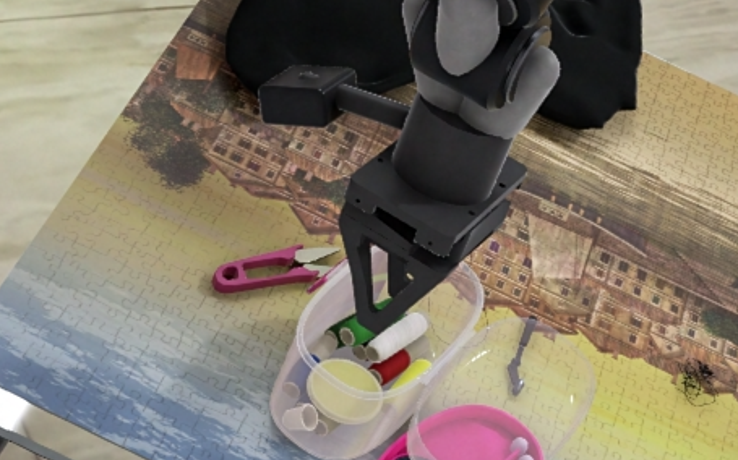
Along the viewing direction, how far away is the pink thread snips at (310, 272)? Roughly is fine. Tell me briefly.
About 117 cm from the camera.
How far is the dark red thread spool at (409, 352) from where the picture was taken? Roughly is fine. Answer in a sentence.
Its depth is about 115 cm.
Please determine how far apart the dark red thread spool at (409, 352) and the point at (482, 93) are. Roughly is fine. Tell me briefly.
Somewhere around 28 cm.
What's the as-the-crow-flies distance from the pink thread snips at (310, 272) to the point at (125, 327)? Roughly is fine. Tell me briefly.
approx 13 cm
